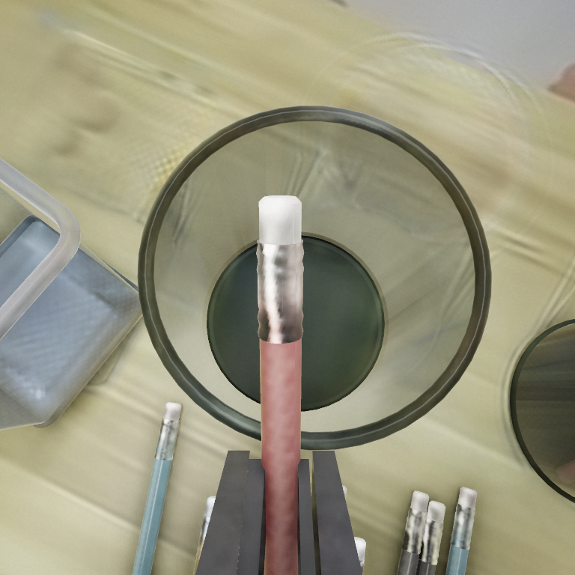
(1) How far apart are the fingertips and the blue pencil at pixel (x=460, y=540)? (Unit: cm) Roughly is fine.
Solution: Something like 14 cm.
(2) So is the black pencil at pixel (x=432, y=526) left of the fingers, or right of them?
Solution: Right, I think.
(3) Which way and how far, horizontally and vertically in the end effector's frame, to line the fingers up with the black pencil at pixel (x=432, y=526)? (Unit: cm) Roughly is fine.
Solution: The gripper should go 6 cm right and 9 cm down.
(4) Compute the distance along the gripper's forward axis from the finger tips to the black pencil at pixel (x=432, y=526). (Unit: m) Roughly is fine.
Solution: About 0.08 m.
